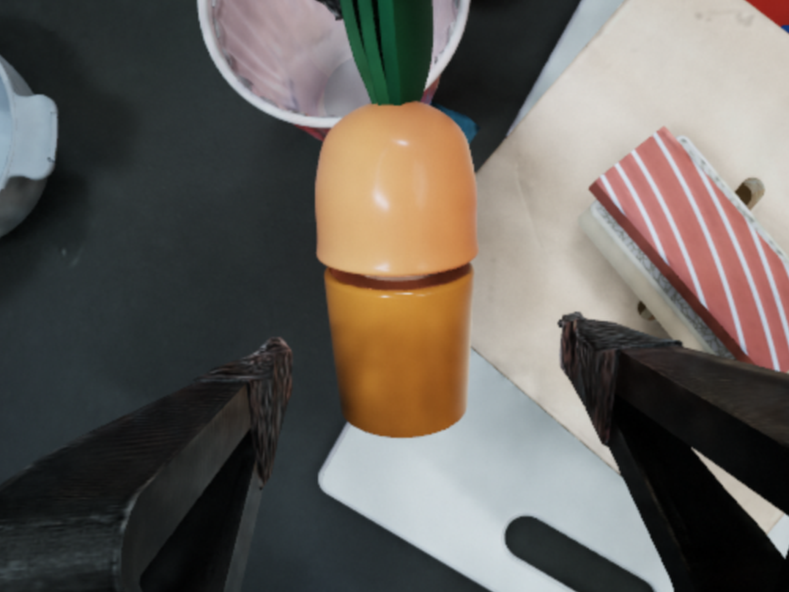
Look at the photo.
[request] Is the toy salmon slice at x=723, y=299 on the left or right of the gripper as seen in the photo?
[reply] right
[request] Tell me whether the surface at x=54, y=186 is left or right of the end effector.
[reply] left
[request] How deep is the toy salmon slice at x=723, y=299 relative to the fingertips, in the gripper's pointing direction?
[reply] ~0.024 m
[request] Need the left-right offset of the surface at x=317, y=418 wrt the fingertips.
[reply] 0.045 m left
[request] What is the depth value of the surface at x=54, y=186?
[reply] ~0.348 m
